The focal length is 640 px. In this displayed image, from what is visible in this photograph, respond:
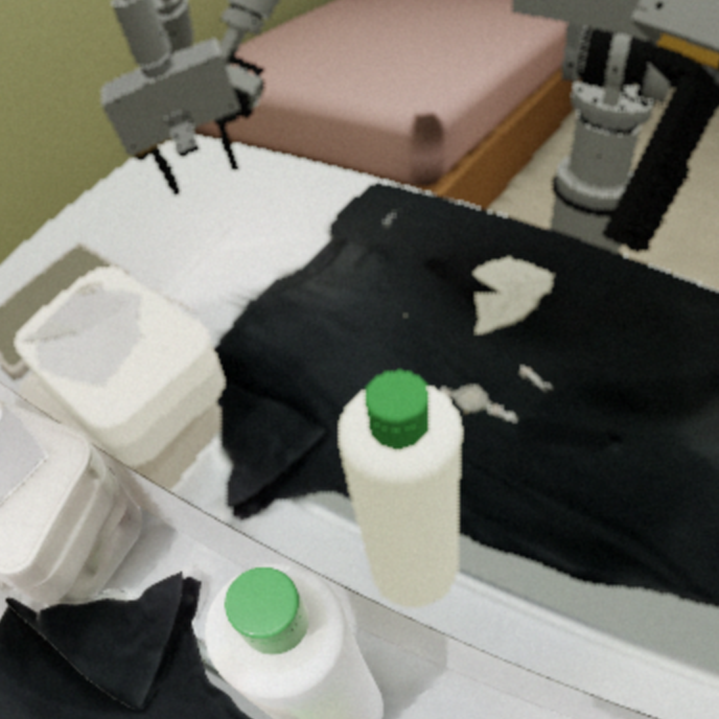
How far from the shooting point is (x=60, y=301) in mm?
306

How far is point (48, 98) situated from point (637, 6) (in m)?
0.188

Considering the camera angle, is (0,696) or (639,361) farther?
(0,696)

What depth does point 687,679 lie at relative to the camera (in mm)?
241

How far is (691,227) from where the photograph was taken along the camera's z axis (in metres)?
0.107

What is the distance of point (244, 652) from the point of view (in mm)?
255

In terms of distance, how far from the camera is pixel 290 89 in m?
0.138

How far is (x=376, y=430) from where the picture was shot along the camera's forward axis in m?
0.222

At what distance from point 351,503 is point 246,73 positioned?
0.192 m

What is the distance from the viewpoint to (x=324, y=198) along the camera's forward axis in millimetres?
156

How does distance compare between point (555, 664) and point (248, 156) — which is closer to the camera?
point (248, 156)

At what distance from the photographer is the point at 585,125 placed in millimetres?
106

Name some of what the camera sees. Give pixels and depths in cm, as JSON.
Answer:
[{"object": "white hair cream bottle", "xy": [334, 708], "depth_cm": 28.9}, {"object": "white case", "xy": [8, 533], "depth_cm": 39.5}]

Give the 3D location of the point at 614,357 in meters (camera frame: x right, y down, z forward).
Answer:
(0.059, -0.001, 0.140)

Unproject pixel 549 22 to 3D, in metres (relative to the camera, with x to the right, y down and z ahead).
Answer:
(0.030, -0.059, 0.096)

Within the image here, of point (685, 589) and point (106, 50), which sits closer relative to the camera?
point (106, 50)

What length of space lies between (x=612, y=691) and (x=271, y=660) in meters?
0.190

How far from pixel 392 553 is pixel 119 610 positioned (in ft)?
0.947
